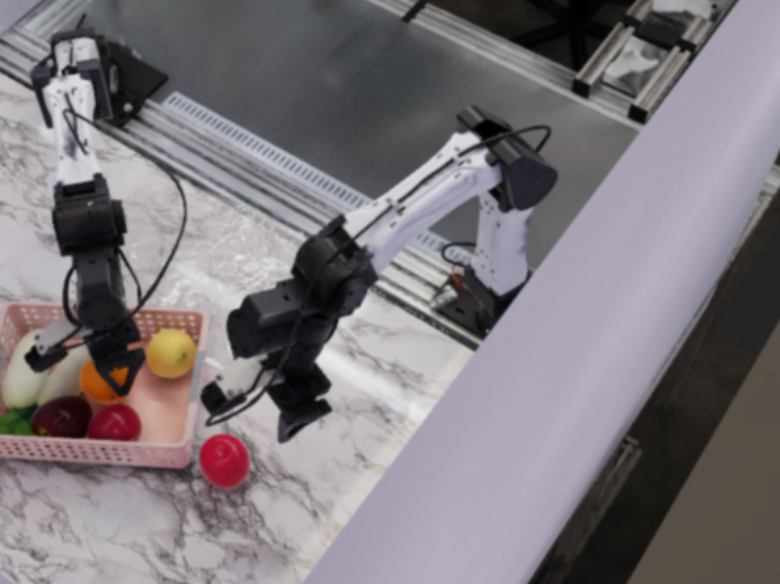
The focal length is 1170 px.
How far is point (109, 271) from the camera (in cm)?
144.1
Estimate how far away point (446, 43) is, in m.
2.01
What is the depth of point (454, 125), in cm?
190.8
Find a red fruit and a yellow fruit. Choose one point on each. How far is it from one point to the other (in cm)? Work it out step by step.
Red fruit: pixel (216, 468), depth ≈ 151.2 cm
Yellow fruit: pixel (171, 350), depth ≈ 159.8 cm
Gap across the image ≈ 16.2 cm
Depth gap = 159.8 − 151.2 = 8.6 cm
Total distance = √(gap across the image² + depth gap²) = √(16.2² + 8.6²) = 18.3 cm
